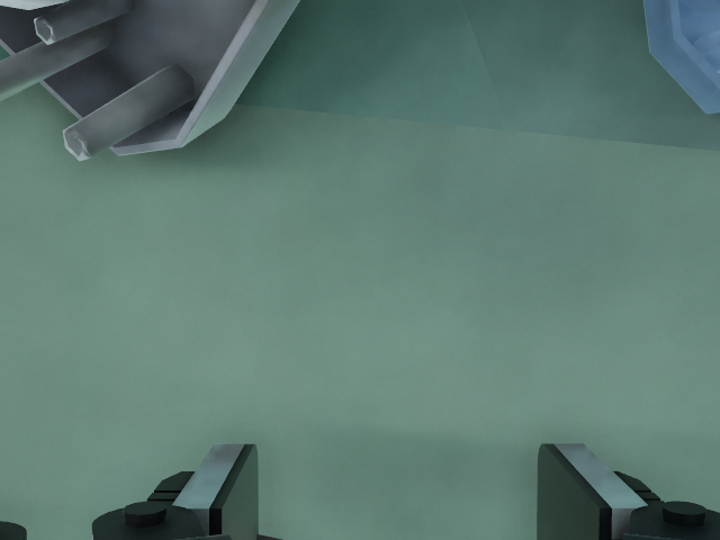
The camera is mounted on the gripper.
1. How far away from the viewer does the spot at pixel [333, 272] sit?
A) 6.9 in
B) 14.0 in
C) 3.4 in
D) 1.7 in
A) 6.9 in
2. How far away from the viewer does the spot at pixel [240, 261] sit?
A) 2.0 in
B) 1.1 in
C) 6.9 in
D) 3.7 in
C) 6.9 in
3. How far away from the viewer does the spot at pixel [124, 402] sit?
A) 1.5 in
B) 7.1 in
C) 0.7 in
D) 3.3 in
B) 7.1 in
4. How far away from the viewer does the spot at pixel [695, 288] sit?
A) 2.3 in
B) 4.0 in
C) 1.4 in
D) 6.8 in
D) 6.8 in
